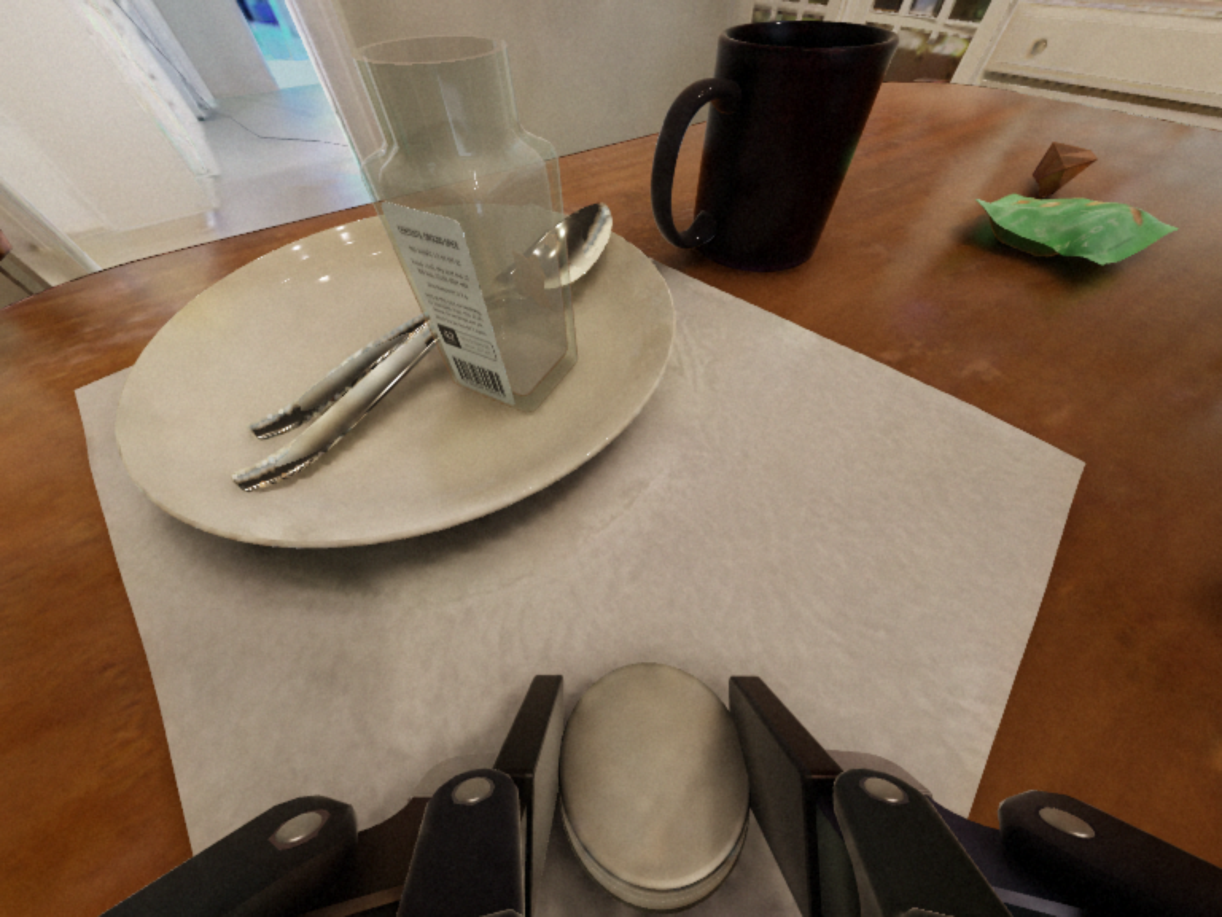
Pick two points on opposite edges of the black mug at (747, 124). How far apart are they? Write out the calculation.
Actual size: about 9.6 cm
Edge pixels: (677, 96), (849, 165)
Size in pixels = sqrt((849 - 677)^2 + (165 - 96)^2) = 185 px
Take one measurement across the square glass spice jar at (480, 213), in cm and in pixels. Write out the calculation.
Actual size: about 5.7 cm
Edge pixels: (394, 252), (559, 178)
Size in pixels = sqrt((559 - 394)^2 + (252 - 178)^2) = 181 px
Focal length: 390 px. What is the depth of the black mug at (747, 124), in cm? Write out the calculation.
Distance = focal length * actual size / size in pixels = 390 * 9.6 / 185 = 20.2 cm
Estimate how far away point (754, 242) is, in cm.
22.6
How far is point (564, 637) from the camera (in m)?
0.120
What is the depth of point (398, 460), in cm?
15.2
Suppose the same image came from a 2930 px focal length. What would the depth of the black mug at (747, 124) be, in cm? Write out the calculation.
Distance = focal length * actual size / size in pixels = 2930 * 9.6 / 185 = 152.0 cm
